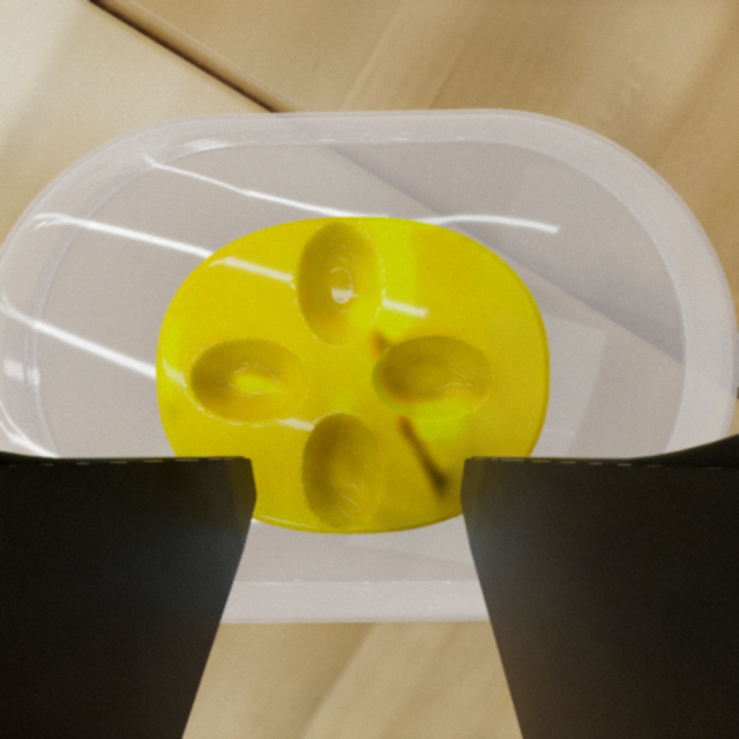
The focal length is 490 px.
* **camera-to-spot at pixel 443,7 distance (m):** 0.174
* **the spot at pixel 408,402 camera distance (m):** 0.133
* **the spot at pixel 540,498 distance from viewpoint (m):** 0.061
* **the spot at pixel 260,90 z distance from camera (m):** 0.178
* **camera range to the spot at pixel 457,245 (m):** 0.130
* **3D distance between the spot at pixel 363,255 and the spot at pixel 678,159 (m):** 0.128
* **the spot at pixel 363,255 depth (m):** 0.133
